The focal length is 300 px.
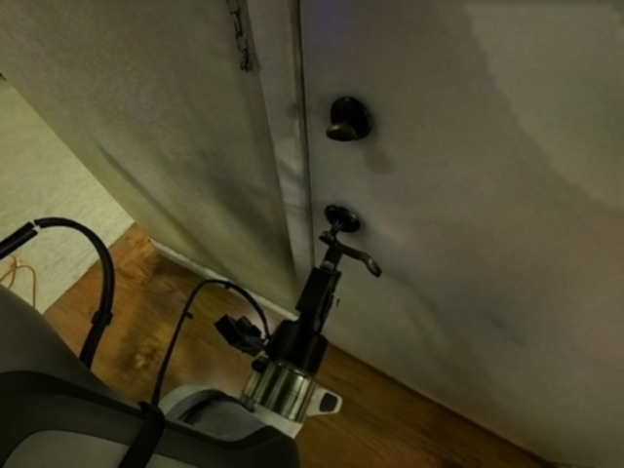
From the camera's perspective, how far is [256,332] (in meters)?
0.452

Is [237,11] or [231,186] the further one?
[231,186]

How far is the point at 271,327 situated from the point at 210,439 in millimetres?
1175

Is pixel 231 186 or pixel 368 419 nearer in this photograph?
pixel 231 186

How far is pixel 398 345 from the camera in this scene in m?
0.901

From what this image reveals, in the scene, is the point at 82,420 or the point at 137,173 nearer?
the point at 82,420

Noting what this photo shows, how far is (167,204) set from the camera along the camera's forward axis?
0.936 metres

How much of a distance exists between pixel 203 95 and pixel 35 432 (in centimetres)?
44.0

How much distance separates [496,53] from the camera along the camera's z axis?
24.4 centimetres

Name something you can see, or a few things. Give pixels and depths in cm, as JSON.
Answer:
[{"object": "door chain link", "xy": [249, 66], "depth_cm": 35.8}]

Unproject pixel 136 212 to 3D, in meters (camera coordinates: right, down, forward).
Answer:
(-0.700, -0.087, 1.205)

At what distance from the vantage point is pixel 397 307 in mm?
702

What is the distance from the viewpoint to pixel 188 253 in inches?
52.12

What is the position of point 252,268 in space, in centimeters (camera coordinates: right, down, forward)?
(-20.4, 11.8, 103.0)

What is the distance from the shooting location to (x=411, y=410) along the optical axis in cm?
116.0

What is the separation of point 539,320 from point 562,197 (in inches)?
10.51

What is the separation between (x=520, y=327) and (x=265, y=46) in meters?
0.580

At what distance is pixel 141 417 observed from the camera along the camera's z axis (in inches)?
7.26
